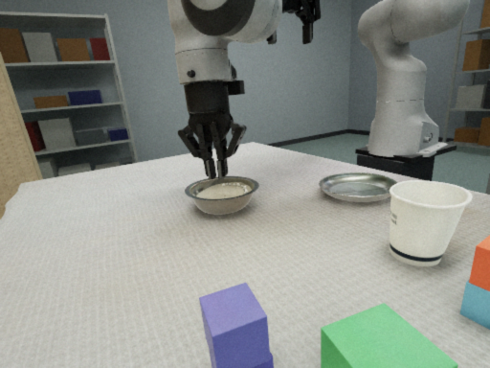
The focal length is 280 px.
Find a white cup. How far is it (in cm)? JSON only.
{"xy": [424, 206], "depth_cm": 26.8}
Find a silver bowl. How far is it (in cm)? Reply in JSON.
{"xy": [194, 188], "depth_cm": 53.0}
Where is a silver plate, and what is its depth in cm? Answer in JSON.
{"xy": [342, 188], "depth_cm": 55.4}
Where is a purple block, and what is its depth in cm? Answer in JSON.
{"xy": [226, 323], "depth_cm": 16.2}
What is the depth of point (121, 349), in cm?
23.6
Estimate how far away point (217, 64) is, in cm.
44.1
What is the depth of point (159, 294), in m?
0.299
